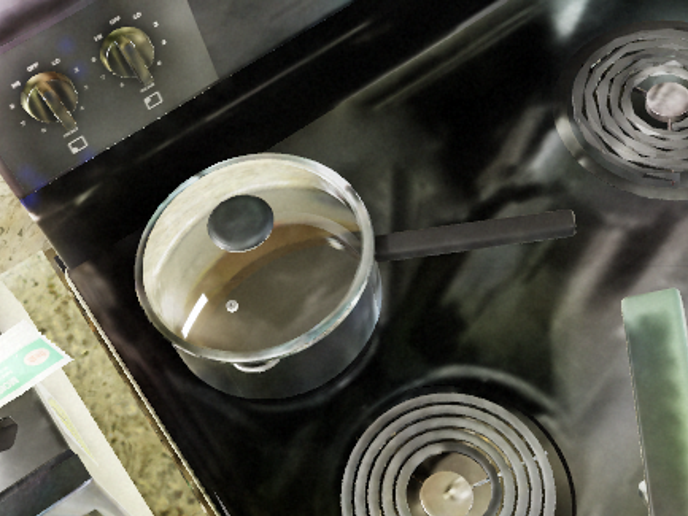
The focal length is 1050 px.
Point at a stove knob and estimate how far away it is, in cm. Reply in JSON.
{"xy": [46, 102], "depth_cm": 80.2}
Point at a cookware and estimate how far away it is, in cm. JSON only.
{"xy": [291, 243], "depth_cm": 84.8}
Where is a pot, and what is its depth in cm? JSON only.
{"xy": [356, 324], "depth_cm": 87.4}
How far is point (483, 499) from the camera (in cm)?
85.8
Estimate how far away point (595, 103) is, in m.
1.019
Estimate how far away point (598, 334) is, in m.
0.915
